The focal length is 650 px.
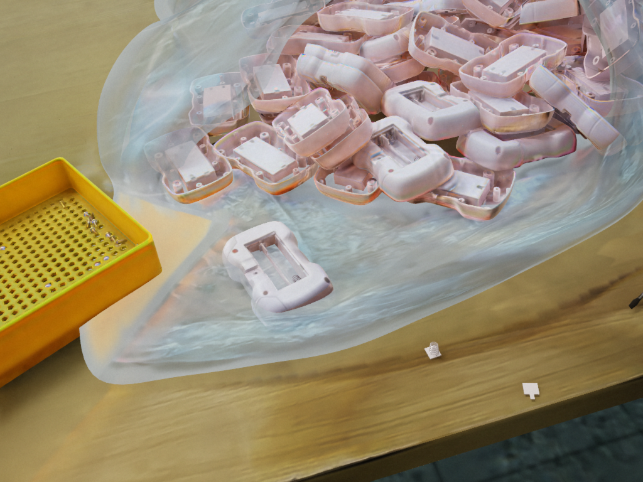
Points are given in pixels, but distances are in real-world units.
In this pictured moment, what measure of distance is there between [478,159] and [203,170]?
22.0 cm

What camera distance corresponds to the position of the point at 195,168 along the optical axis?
0.532 m

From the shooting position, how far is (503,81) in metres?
0.533

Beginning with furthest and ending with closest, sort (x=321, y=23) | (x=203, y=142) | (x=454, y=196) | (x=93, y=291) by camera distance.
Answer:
1. (x=321, y=23)
2. (x=203, y=142)
3. (x=454, y=196)
4. (x=93, y=291)

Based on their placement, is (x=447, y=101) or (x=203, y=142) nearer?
(x=447, y=101)

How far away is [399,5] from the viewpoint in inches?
24.90

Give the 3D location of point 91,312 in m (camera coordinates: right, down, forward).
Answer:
(-0.153, 0.048, 0.431)

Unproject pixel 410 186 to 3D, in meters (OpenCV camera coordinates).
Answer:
(0.065, -0.039, 0.466)

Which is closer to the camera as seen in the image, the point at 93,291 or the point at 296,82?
the point at 93,291

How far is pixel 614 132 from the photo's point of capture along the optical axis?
1.554ft

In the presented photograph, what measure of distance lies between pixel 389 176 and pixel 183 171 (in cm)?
17.4

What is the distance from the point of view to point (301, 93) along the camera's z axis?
0.586 meters

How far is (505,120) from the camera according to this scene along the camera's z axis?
0.488 m

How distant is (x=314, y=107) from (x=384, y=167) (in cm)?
9.9

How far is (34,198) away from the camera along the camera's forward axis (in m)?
0.519

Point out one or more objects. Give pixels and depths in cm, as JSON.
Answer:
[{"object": "plastic housing", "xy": [564, 105], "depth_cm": 49.4}, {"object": "yellow perforated tray", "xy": [33, 331], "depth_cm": 40.6}]

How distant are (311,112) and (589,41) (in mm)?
251

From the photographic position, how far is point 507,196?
0.466 meters
